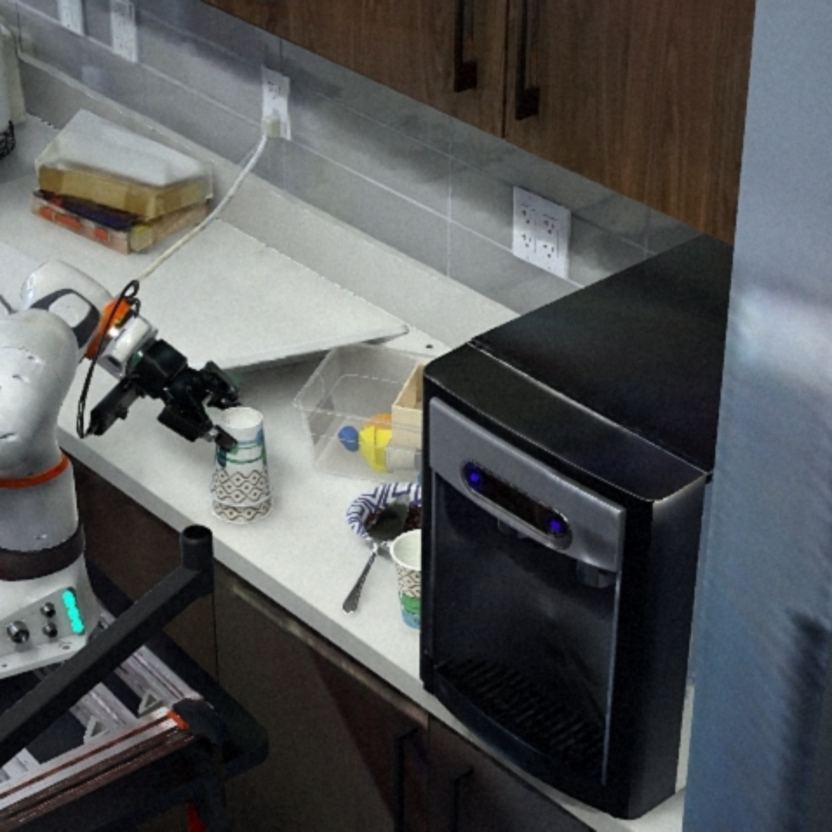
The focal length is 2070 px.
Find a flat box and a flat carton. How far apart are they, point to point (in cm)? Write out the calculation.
Flat box: pixel (67, 209), depth ≈ 355.1 cm
Flat carton: pixel (145, 178), depth ≈ 353.7 cm
Gap in the image plane ≈ 14.6 cm
Depth gap = 355.1 - 353.7 = 1.4 cm
Total distance = sqrt(gap in the image plane^2 + depth gap^2) = sqrt(14.6^2 + 1.4^2) = 14.7 cm
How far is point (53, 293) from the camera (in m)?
2.732
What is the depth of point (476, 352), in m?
2.353
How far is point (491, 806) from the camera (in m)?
2.549
